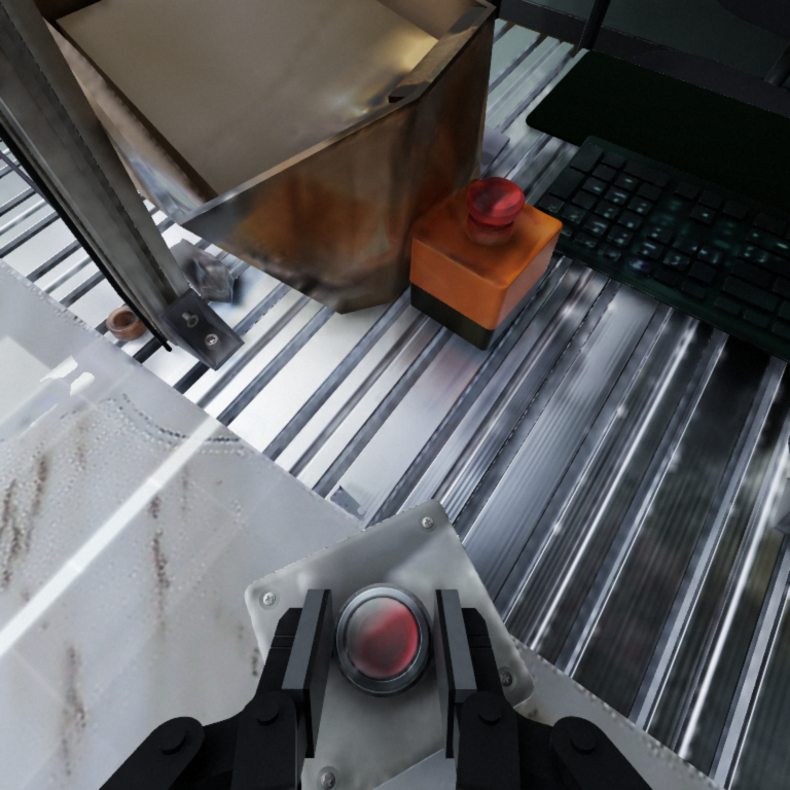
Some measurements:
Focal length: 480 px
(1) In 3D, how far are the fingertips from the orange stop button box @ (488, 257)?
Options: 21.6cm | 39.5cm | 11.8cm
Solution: 21.6cm
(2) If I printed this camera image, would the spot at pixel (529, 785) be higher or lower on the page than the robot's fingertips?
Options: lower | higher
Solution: lower
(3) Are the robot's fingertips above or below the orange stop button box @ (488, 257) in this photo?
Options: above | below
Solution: below
